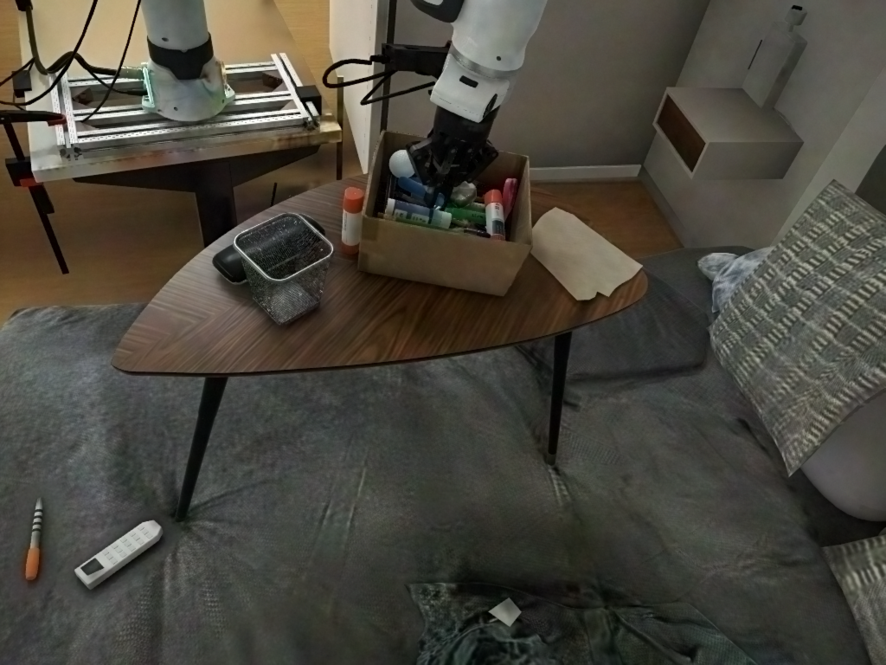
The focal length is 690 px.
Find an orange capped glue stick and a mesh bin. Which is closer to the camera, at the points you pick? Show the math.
Orange capped glue stick: pixel (495, 220), depth ≈ 100.7 cm
Mesh bin: pixel (296, 308), depth ≈ 89.6 cm
Depths: 89.6 < 100.7
Answer: mesh bin
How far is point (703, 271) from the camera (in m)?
1.773
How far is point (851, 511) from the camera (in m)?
1.319
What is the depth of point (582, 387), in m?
1.505
